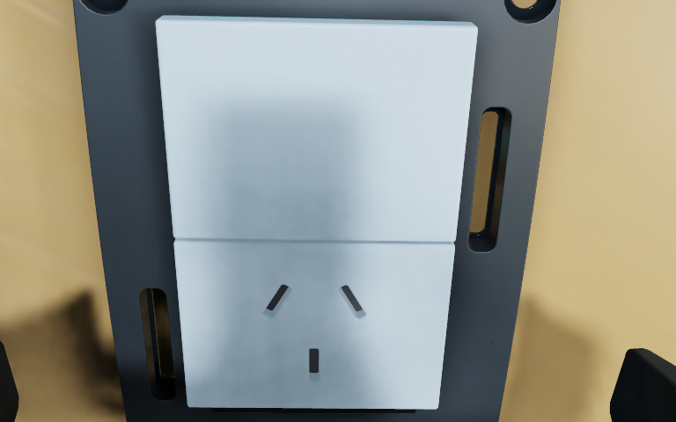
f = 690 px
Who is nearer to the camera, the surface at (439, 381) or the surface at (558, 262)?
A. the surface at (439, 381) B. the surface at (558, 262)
A. the surface at (439, 381)
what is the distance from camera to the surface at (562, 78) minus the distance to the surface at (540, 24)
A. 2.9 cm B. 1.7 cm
A. 2.9 cm
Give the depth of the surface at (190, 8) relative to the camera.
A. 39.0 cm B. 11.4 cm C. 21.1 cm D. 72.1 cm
B. 11.4 cm
